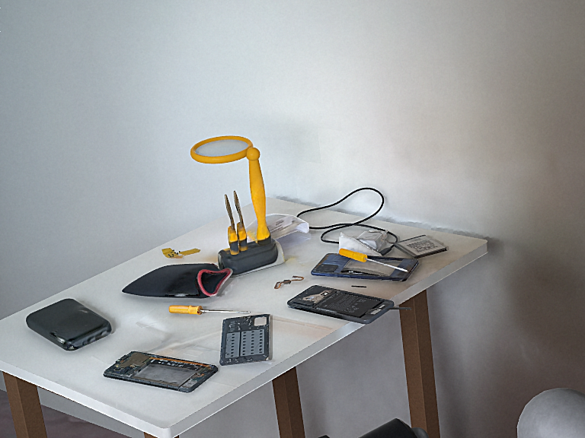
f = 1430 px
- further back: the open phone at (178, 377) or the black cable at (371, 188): The black cable
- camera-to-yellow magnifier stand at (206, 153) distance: 2.3 metres
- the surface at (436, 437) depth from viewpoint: 2.5 metres
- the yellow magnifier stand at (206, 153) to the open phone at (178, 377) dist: 0.4 metres
